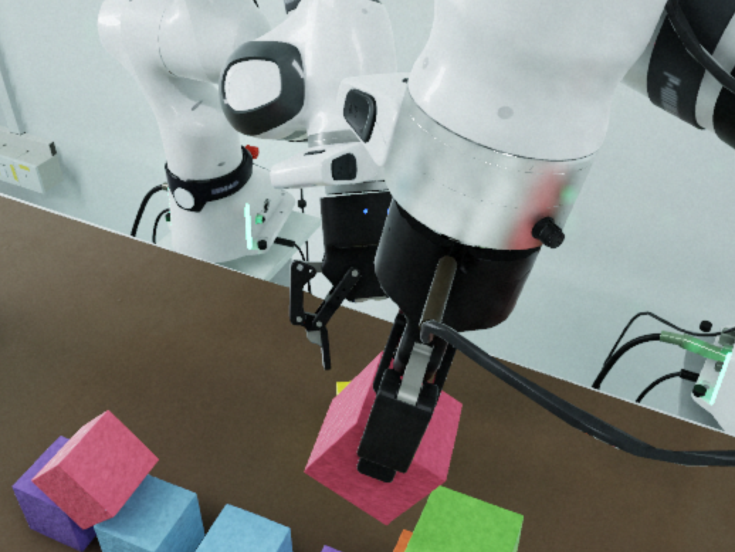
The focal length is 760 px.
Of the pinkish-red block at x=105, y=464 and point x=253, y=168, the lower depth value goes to the pinkish-red block at x=105, y=464.
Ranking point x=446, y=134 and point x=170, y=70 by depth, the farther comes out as point x=170, y=70.
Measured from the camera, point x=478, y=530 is 500 millimetres away.
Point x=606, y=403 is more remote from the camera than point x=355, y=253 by 125 millimetres.
